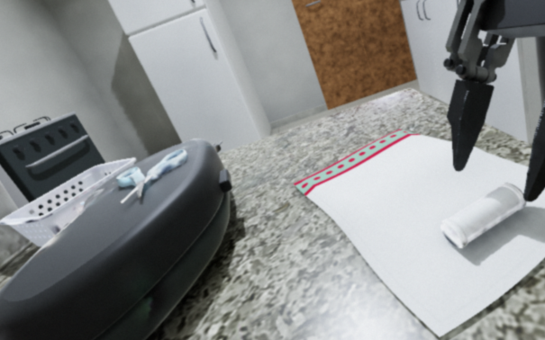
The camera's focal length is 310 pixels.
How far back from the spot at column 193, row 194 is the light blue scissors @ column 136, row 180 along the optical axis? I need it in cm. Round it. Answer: 4 cm.
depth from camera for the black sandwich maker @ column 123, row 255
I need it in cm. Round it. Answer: 22 cm.
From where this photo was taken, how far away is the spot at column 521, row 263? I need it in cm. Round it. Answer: 16 cm.
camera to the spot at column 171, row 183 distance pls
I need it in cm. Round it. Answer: 29 cm.
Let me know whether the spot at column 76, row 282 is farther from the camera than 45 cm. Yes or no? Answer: No.
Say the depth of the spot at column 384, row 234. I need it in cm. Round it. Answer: 22 cm.
